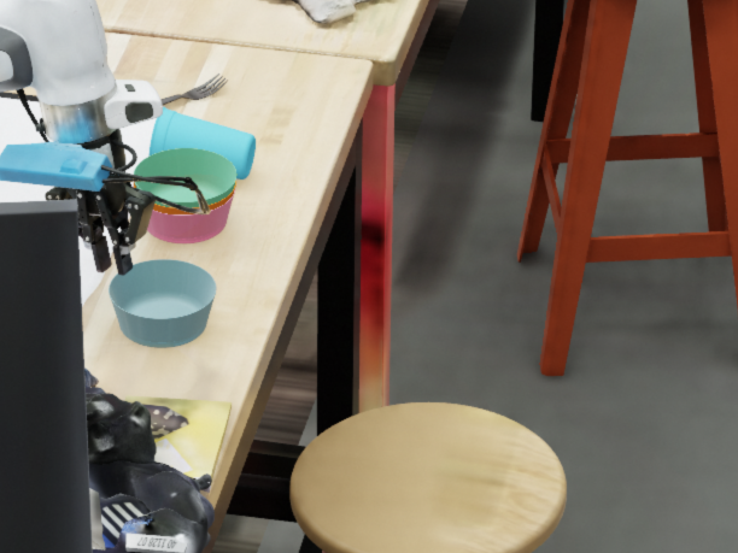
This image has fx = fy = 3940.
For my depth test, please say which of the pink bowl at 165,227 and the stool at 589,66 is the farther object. stool
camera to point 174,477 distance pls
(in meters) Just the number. 4.09
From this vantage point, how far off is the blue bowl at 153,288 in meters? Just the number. 4.46
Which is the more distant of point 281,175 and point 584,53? point 584,53
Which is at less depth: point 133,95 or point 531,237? point 133,95
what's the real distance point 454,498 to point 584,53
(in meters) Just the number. 1.32
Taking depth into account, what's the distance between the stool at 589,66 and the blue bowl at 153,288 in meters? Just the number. 1.54
